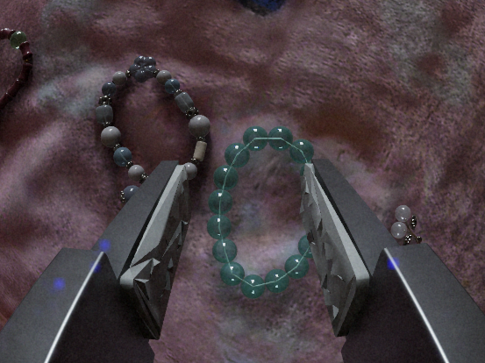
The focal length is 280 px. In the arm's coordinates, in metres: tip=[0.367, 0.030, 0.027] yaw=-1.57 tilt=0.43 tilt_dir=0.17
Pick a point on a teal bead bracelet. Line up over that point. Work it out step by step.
Teal bead bracelet: pixel (216, 202)
Spot straight below the gripper: (256, 181)
Error right in the picture ≈ -0.016 m
Error up in the picture ≈ -0.008 m
Picture right, in the arm's axes = (cos(yaw), sin(yaw)) = (cos(-1.57), sin(-1.57)) = (0.001, -1.000)
Picture up, in the arm's axes = (-sin(yaw), cos(yaw)) = (1.000, 0.001)
Move = error right × picture right + error up × picture up = -0.016 × (0.001, -1.000) + (-0.008) × (1.000, 0.001) = (-0.008, 0.016) m
Goal = tip + move = (0.367, 0.030) + (-0.008, 0.016) = (0.359, 0.046) m
Length of the move = √((-0.008)² + 0.016²) = 0.018 m
Lined up before the move (within 0.02 m)? 0.018 < 0.02, so yes
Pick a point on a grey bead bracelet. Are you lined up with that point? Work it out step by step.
Grey bead bracelet: pixel (143, 66)
Spot straight below the gripper: (256, 181)
Error right in the picture ≈ -0.053 m
Error up in the picture ≈ 0.056 m
Picture right, in the arm's axes = (cos(yaw), sin(yaw)) = (cos(-1.57), sin(-1.57)) = (0.001, -1.000)
Picture up, in the arm's axes = (-sin(yaw), cos(yaw)) = (1.000, 0.001)
Move = error right × picture right + error up × picture up = -0.053 × (0.001, -1.000) + 0.056 × (1.000, 0.001) = (0.056, 0.053) m
Goal = tip + move = (0.367, 0.030) + (0.056, 0.053) = (0.423, 0.083) m
Length of the move = √(0.056² + 0.053²) = 0.077 m
Lined up (within 0.02 m)? 0.077 ≥ 0.02, so no
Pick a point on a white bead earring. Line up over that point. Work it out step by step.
White bead earring: pixel (402, 216)
Spot straight below the gripper: (256, 181)
Error right in the picture ≈ 0.069 m
Error up in the picture ≈ -0.017 m
Picture right, in the arm's axes = (cos(yaw), sin(yaw)) = (cos(-1.57), sin(-1.57)) = (0.001, -1.000)
Picture up, in the arm's axes = (-sin(yaw), cos(yaw)) = (1.000, 0.001)
Move = error right × picture right + error up × picture up = 0.069 × (0.001, -1.000) + (-0.017) × (1.000, 0.001) = (-0.017, -0.069) m
Goal = tip + move = (0.367, 0.030) + (-0.017, -0.069) = (0.350, -0.039) m
Length of the move = √((-0.017)² + (-0.069)²) = 0.071 m
Lined up before the move (within 0.02 m)? 0.071 ≥ 0.02, so no
